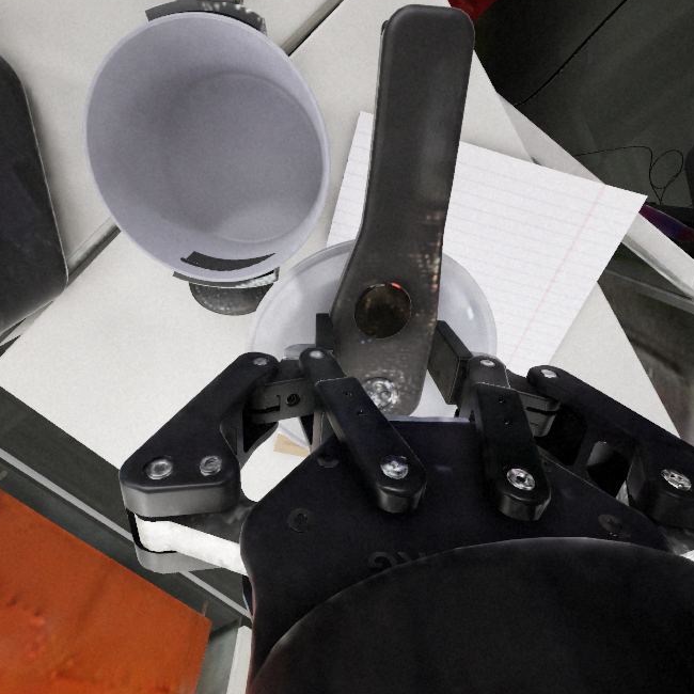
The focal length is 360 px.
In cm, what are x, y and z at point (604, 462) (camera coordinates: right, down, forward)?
(7.6, 3.4, 11.5)

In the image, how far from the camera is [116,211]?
17.7cm

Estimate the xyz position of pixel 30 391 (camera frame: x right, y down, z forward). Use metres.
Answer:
(-0.292, 0.040, 0.315)

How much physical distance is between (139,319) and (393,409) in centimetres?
23.3

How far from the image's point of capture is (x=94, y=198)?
24.5 centimetres

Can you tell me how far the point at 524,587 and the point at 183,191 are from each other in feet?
0.93

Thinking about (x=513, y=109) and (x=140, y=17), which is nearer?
(x=140, y=17)

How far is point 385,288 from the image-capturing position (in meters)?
0.15

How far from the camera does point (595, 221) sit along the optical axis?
0.894 ft

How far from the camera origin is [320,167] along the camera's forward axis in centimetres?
24.3

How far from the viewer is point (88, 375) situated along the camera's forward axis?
311mm

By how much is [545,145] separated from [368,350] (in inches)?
11.00

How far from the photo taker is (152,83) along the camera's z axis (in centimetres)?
18.3

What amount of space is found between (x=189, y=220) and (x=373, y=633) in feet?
0.89

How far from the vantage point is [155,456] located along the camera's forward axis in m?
0.08

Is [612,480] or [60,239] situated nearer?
[612,480]

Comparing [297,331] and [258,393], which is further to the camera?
[297,331]
